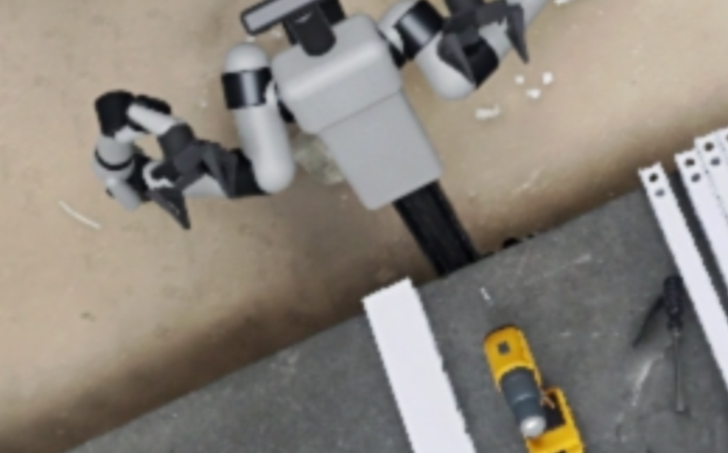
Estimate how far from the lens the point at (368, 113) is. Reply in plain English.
2.55 m or so.
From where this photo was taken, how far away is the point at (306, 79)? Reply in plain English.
Approximately 2.43 m.
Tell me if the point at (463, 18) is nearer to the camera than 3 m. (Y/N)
Y
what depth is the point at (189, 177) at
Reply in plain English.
Depth: 2.29 m.
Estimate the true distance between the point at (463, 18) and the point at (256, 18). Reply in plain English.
About 0.35 m apart.
